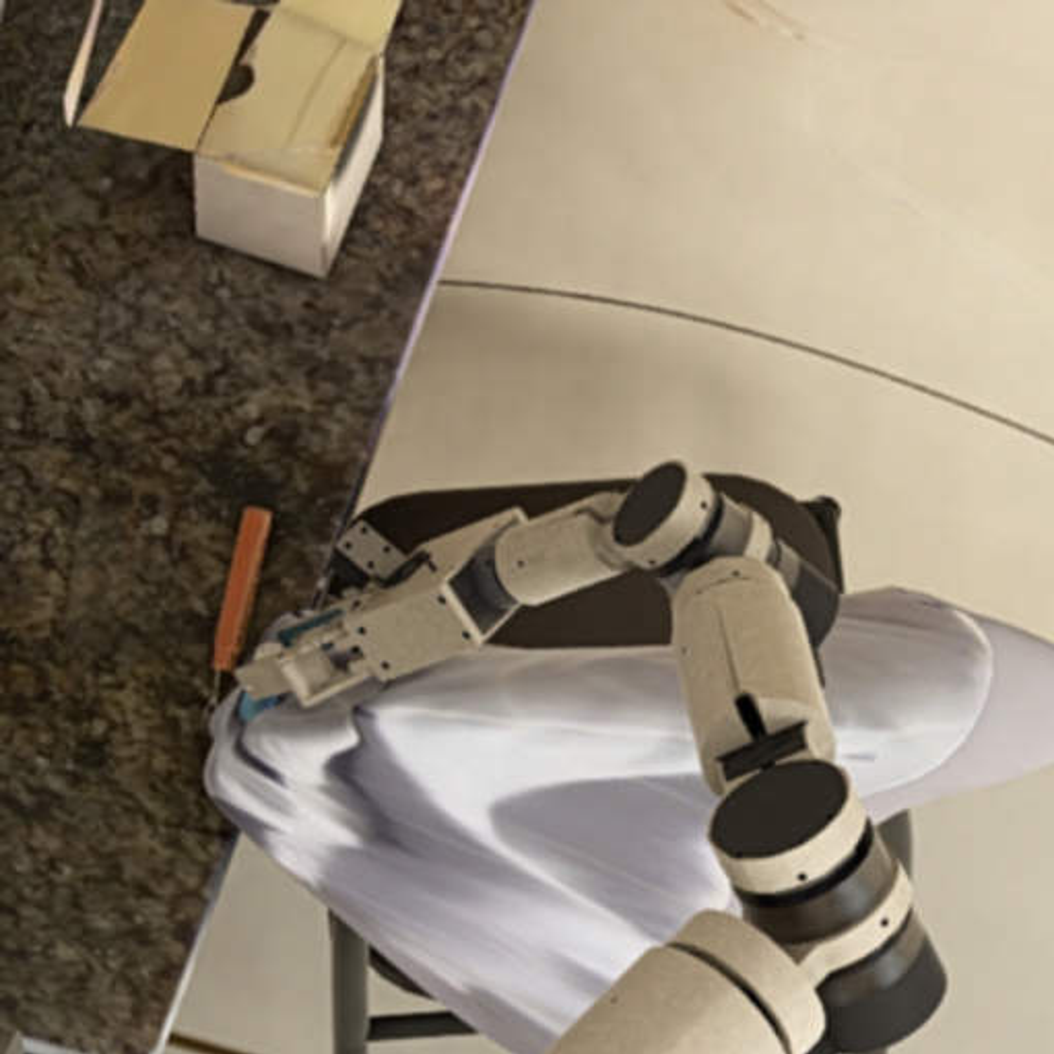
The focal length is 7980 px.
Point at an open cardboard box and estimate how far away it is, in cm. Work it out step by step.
Position in the image: (236, 81)
Opposite edges: (115, 57), (379, 145)
Size in pixels = sqrt((379 - 115)**2 + (145 - 57)**2) = 278 px
Actual size ~ 16.2 cm
Depth = focal length * actual size / size in pixels = 7980 * 16.2 / 278 = 465.0 cm
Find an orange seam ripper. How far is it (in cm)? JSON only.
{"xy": [256, 516], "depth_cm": 449.8}
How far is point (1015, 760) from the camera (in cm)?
442.2
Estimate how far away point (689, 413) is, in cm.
515.3
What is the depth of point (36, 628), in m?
4.465
